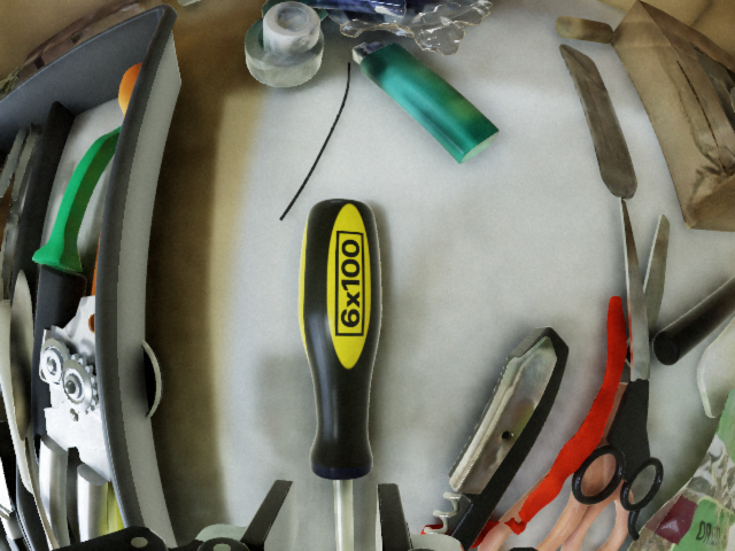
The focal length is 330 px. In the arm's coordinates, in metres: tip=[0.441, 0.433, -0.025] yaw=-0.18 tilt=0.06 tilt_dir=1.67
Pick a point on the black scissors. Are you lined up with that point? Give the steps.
Black scissors: pixel (632, 445)
Where the gripper would land: (338, 495)
Offset right in the image ≈ 0.125 m
Offset up in the image ≈ 0.004 m
Image right, in the arm's axes = (cos(yaw), sin(yaw)) = (cos(-0.18), sin(-0.18)) = (0.984, -0.179)
Image up, in the arm's axes = (-sin(yaw), cos(yaw)) = (0.179, 0.984)
Move = offset right * image right + offset up * image up = 0.125 * (0.984, -0.179) + 0.004 * (0.179, 0.984) = (0.124, -0.018) m
Goal = tip + move = (0.441, 0.433) + (0.124, -0.018) = (0.565, 0.415) m
Distance to move = sqrt(0.124^2 + (-0.018)^2) = 0.125 m
Lined up (within 0.02 m)? 0.125 >= 0.02, so no
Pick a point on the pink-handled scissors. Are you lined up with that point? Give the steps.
Pink-handled scissors: pixel (558, 473)
Where the gripper would land: (338, 495)
Offset right in the image ≈ 0.085 m
Offset up in the image ≈ 0.000 m
Image right, in the arm's axes = (cos(yaw), sin(yaw)) = (cos(-0.18), sin(-0.18)) = (0.984, -0.179)
Image up, in the arm's axes = (-sin(yaw), cos(yaw)) = (0.179, 0.984)
Move = offset right * image right + offset up * image up = 0.085 * (0.984, -0.179) + 0.000 * (0.179, 0.984) = (0.084, -0.015) m
Goal = tip + move = (0.441, 0.433) + (0.084, -0.015) = (0.525, 0.418) m
Distance to move = sqrt(0.084^2 + (-0.015)^2) = 0.085 m
Lined up (within 0.02 m)? 0.085 >= 0.02, so no
